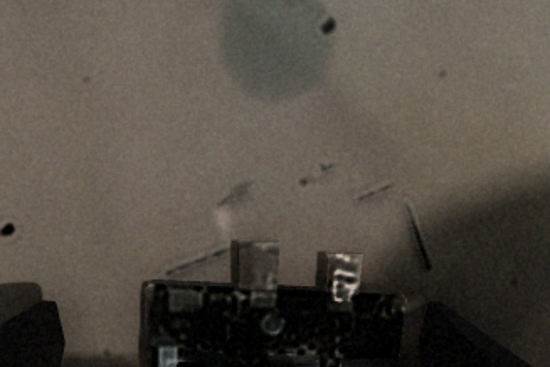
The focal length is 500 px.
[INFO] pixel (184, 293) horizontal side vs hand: left
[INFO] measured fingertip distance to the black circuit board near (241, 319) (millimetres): 9
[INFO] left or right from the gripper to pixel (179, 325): left
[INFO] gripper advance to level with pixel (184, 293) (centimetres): 1
